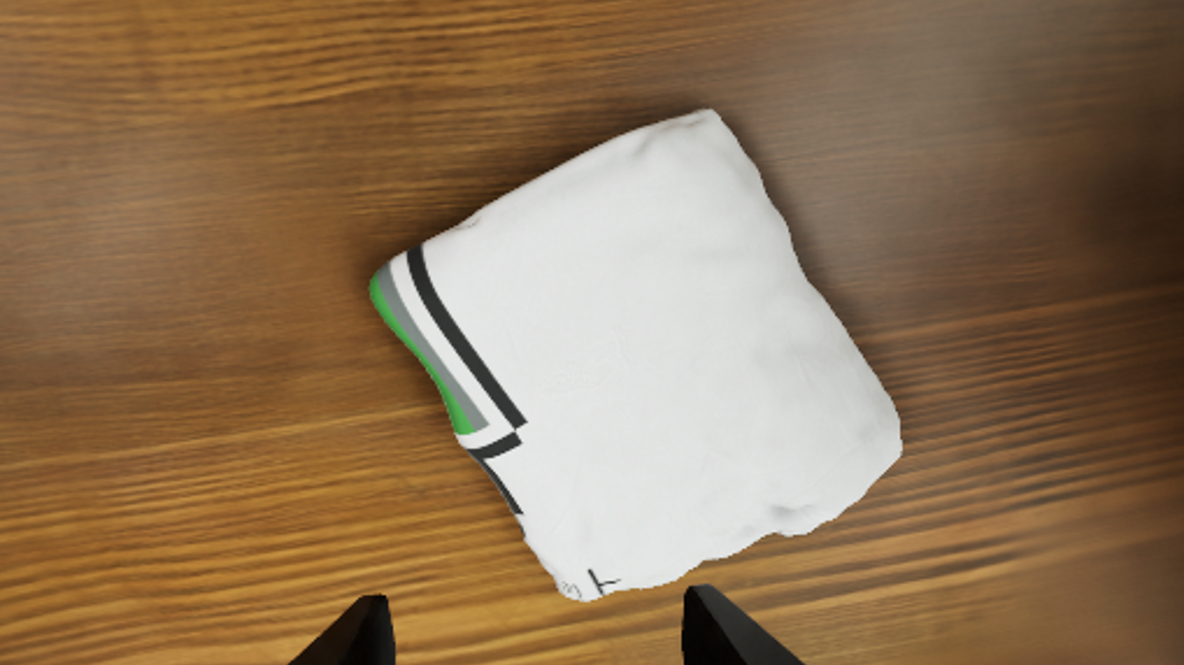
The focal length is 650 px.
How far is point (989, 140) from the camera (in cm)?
26.0
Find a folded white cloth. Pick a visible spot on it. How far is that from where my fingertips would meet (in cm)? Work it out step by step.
Where the fingertips would meet: pixel (540, 623), depth: about 9.9 cm
Folded white cloth: pixel (673, 398), depth: about 24.4 cm
Ahead = object depth - fingertip depth = 24.4 - 9.9 = 14.5 cm
Right of the fingertips: about 4.1 cm
Down from the fingertips: about -3.3 cm
Straight-line distance = sqrt(ahead^2 + right^2 + down^2) = sqrt(14.5^2 + 4.1^2 + (-3.3)^2) = 15.4 cm
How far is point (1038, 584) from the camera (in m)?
0.351
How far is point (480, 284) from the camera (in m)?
0.227
